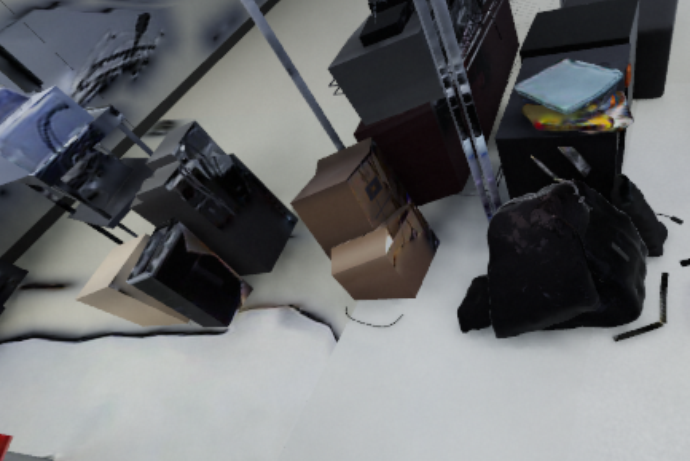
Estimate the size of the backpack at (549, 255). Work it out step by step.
True span ≈ 48.2 cm
Endpoints: (487, 261), (646, 246)
Span in pixels = √((646 − 487)² + (261 − 246)²) = 160 px
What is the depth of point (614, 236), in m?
1.072
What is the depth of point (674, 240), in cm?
126.4
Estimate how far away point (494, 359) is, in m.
1.250
